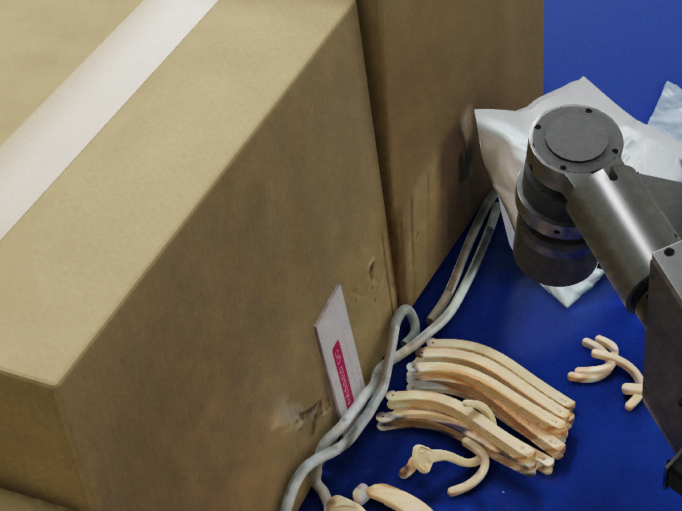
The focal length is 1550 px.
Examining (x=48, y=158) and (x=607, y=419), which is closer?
(x=48, y=158)

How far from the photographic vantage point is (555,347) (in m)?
1.218

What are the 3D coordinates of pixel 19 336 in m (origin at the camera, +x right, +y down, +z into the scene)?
(-0.166, 0.042, 0.798)

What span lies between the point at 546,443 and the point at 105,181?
39.6cm

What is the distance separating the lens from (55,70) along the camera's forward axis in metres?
0.995

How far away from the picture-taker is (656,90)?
4.917 ft

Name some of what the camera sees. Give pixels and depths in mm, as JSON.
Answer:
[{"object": "beige bar", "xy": [551, 444], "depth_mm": 1110}, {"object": "light grey cable", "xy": [292, 492], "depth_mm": 1050}]

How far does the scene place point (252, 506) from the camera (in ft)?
3.317

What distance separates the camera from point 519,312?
4.100 feet

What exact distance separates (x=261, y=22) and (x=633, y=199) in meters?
0.293

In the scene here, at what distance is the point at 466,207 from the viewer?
131.9 centimetres

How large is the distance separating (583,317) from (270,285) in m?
0.349

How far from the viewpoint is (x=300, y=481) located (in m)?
1.057

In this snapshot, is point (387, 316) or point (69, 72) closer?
point (69, 72)

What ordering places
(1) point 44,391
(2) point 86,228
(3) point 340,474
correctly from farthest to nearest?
(3) point 340,474 → (2) point 86,228 → (1) point 44,391

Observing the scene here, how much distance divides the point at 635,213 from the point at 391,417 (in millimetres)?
321

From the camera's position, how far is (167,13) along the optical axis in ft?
3.441

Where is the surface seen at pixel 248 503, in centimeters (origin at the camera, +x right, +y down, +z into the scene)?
(-6.0, 16.0, 100.3)
